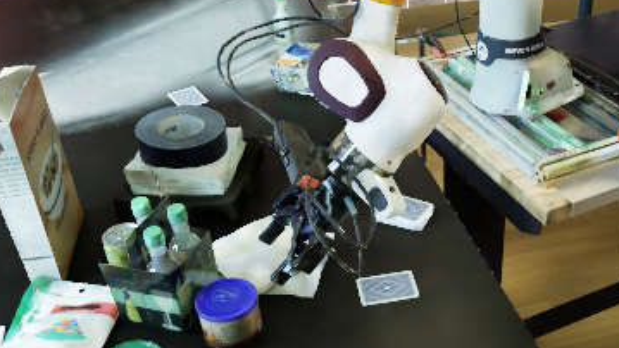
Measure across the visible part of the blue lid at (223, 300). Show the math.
Physical span ≈ 8.6 cm
Edges: (196, 310), (256, 290)
Span in the image = √((256 − 196)² + (310 − 290)²) = 63 px
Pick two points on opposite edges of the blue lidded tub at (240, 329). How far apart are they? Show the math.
Physical span ≈ 8.2 cm
Edges: (203, 336), (261, 322)
Span in the image = √((261 − 203)² + (336 − 322)²) = 60 px
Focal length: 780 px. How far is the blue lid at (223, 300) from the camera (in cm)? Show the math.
Depth = focal length × physical span ÷ span in the image = 780 × 8.6 ÷ 63 = 106.5 cm
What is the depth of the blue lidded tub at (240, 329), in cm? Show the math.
Depth = focal length × physical span ÷ span in the image = 780 × 8.2 ÷ 60 = 106.6 cm
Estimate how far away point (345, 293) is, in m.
1.20
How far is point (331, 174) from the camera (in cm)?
102.3
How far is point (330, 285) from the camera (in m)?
1.21
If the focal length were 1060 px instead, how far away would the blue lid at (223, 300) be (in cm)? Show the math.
Depth = focal length × physical span ÷ span in the image = 1060 × 8.6 ÷ 63 = 144.7 cm
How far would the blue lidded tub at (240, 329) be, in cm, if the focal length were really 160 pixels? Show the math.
Depth = focal length × physical span ÷ span in the image = 160 × 8.2 ÷ 60 = 21.9 cm
